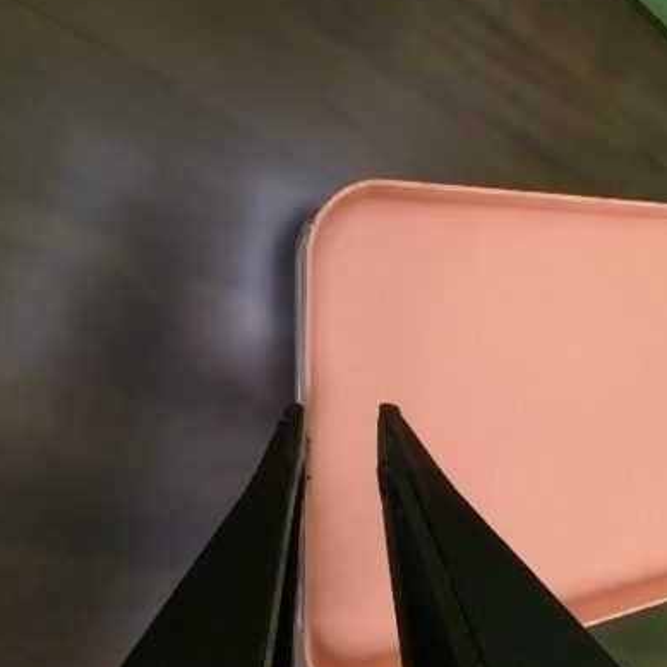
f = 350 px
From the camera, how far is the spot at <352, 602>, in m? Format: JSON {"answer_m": 0.175}
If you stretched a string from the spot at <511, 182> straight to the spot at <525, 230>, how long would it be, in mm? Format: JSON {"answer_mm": 64}
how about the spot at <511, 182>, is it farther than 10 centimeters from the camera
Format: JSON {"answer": true}
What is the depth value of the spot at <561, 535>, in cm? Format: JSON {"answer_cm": 20.8}
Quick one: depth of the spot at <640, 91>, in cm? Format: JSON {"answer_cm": 23.2}
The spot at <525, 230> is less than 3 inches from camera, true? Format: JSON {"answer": false}
